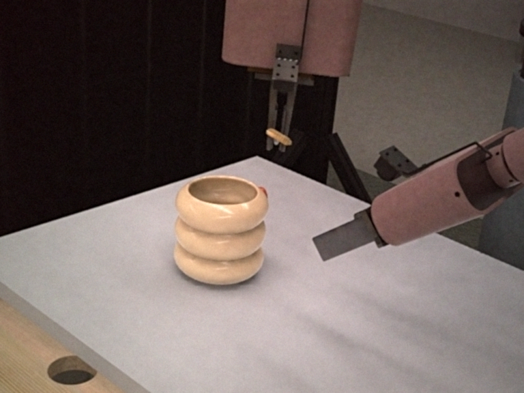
Question: What's the actual width across the cream ribbed jar near column 209, row 248, in m?
Answer: 0.103 meters.

Question: The cream ribbed jar near column 209, row 248 is how far from the camera, in m?
Answer: 0.946 meters.

